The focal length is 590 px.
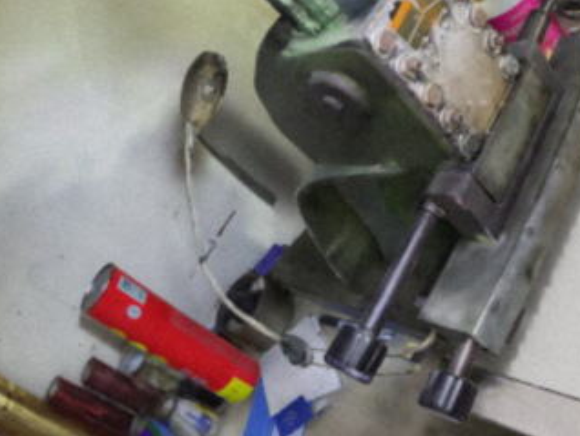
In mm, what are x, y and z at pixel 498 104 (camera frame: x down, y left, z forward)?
(-69, -126, 335)

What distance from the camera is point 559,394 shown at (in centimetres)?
32.4

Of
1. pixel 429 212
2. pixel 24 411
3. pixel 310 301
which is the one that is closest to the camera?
pixel 429 212

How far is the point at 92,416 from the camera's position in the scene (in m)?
0.72

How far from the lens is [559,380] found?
0.33m

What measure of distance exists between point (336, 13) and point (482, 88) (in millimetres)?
100

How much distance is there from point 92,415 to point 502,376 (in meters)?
0.56

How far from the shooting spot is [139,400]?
0.76 meters

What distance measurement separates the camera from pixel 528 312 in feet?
1.23

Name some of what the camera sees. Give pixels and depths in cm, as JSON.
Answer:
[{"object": "red cylinder can", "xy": [228, 369], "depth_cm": 73.1}]

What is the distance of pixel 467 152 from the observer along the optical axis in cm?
32.0

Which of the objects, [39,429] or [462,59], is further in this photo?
[39,429]

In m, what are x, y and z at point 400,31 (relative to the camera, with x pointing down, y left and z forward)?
(-0.097, -0.056, 0.291)

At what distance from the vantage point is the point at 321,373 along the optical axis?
0.67 meters

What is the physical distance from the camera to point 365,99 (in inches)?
13.01

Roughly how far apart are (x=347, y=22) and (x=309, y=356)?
0.28 meters

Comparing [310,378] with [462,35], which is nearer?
[462,35]

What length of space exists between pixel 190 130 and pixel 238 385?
0.38 meters
